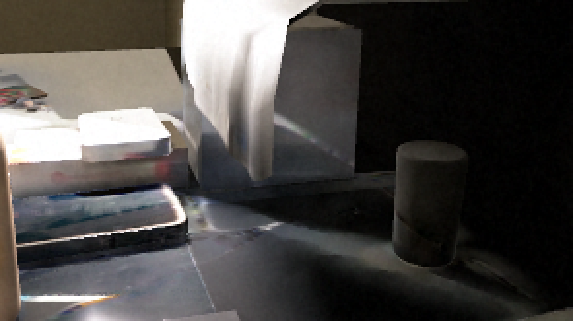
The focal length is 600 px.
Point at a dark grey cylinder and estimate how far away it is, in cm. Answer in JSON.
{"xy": [420, 240], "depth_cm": 36.4}
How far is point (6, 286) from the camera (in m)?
0.305
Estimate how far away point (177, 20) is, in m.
1.952
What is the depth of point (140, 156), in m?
0.460
